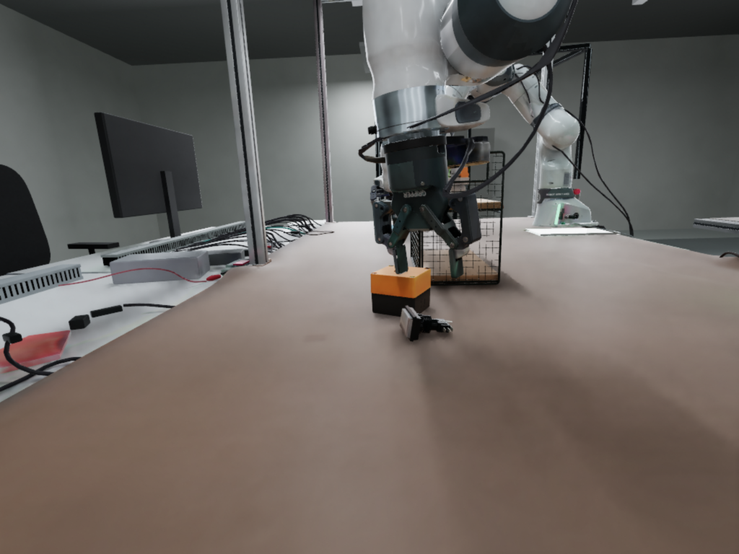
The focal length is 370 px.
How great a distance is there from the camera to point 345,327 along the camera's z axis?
54.7cm

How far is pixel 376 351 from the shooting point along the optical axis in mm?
463

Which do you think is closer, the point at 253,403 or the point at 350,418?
the point at 350,418

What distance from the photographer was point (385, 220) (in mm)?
531

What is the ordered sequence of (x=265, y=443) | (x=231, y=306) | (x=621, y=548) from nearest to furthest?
(x=621, y=548) → (x=265, y=443) → (x=231, y=306)

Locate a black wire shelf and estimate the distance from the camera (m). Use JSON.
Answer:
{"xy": [442, 270], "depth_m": 0.784}

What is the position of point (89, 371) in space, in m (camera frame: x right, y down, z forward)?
(-0.326, 0.110, 0.435)

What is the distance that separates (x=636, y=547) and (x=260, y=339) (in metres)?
0.431

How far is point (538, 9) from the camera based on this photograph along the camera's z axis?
318 millimetres

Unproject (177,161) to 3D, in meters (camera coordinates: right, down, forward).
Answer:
(-0.862, -0.519, 1.679)

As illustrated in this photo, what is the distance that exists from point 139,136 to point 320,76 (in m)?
0.985

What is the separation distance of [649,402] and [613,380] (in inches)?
1.63

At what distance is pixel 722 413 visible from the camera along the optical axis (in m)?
0.320

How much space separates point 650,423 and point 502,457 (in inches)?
5.45

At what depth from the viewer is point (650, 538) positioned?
0.695 feet

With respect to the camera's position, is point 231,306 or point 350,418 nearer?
point 350,418

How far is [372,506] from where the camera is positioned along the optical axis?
239 millimetres

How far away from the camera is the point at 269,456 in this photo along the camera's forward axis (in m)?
0.287
